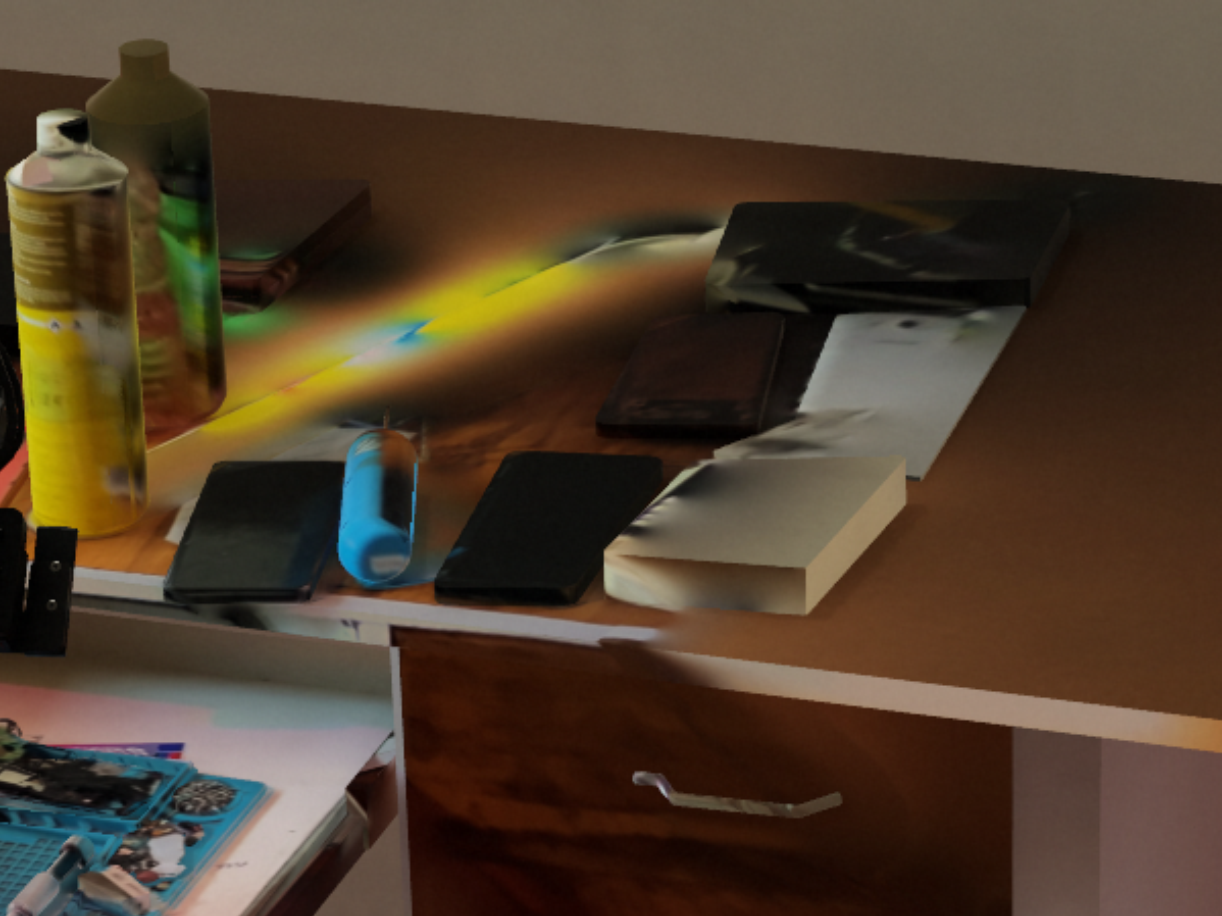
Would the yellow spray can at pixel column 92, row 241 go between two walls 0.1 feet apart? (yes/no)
No
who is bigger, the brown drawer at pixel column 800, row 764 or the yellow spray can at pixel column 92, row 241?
The brown drawer
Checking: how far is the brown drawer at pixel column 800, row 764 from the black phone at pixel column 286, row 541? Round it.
1 foot
